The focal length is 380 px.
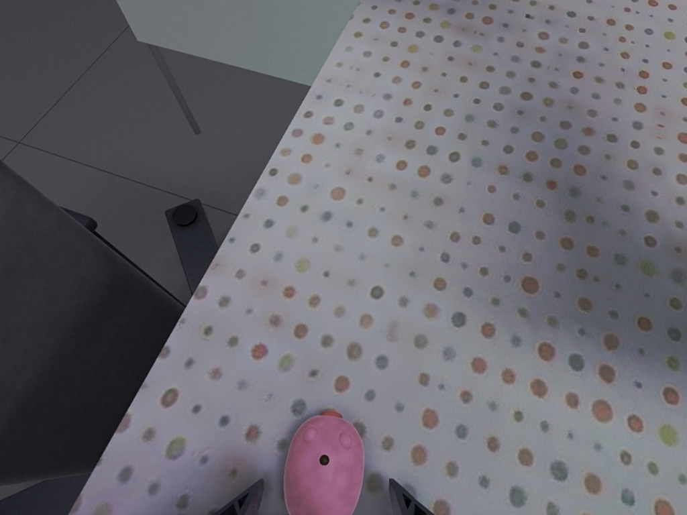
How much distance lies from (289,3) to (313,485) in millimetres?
672

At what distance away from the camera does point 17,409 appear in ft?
0.55

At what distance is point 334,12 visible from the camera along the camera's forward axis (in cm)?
58.7

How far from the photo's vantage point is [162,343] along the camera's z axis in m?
0.26

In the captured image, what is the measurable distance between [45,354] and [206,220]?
0.79 meters

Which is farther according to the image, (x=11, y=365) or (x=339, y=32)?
(x=339, y=32)

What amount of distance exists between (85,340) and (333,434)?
0.14m

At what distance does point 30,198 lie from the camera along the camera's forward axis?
0.14 metres

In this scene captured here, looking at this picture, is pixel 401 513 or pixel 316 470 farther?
pixel 316 470

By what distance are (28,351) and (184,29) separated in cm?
74.8

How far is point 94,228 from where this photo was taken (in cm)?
57.8

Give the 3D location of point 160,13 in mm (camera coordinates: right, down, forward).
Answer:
(-339, -452, 706)

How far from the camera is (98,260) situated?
0.18 meters

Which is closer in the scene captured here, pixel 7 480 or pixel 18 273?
pixel 18 273

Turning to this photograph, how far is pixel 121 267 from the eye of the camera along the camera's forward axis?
203 mm

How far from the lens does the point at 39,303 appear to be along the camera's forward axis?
0.16 metres

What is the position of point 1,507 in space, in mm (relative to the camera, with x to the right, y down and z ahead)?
(-603, 440, 671)
